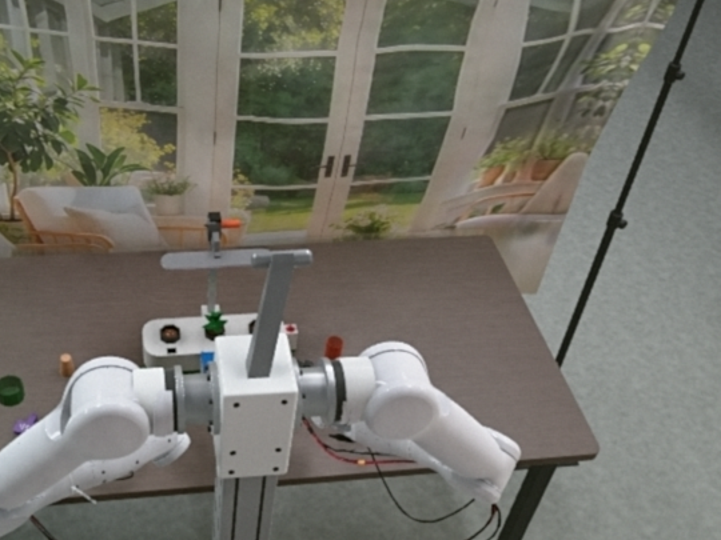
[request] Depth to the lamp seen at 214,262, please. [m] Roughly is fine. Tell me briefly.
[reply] Roughly 2.0 m.
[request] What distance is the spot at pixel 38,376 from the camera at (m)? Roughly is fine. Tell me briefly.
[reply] 2.0 m, roughly.
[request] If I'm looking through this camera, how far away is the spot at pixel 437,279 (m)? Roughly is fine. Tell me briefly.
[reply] 2.5 m, roughly.
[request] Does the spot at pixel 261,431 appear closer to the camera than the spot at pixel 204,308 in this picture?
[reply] yes
